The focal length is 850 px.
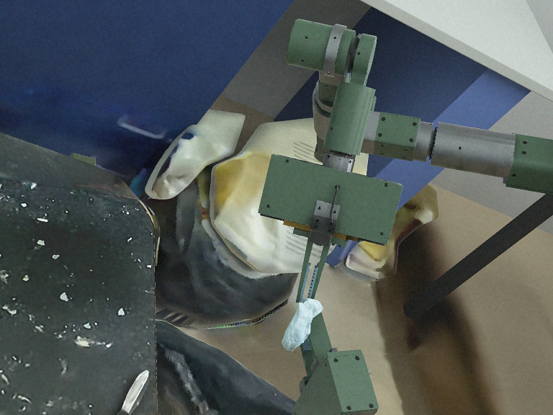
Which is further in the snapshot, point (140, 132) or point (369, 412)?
point (140, 132)

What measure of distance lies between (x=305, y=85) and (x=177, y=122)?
0.792 metres

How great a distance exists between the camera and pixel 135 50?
183.2 centimetres

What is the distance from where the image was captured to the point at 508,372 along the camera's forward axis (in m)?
2.722

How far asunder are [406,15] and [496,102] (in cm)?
40.3

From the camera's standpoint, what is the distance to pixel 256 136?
198.0cm

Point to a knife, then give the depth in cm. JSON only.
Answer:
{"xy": [144, 379], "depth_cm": 69.8}

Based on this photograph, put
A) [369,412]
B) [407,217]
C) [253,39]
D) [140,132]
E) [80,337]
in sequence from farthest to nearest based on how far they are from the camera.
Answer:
[407,217] → [140,132] → [253,39] → [369,412] → [80,337]

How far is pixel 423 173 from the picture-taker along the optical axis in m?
2.255

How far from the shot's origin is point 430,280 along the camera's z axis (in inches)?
109.47

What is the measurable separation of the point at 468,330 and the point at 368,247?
0.530m

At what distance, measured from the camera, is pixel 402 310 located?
8.508 feet

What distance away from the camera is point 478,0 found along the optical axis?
2119 millimetres

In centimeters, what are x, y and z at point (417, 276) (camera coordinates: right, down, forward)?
(45.3, 22.2, 275.2)

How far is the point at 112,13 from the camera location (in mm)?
1752

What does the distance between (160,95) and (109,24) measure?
22.9 cm

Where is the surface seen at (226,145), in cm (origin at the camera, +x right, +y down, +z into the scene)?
(-12.1, -14.9, 204.2)

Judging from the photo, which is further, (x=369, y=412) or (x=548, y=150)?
(x=548, y=150)
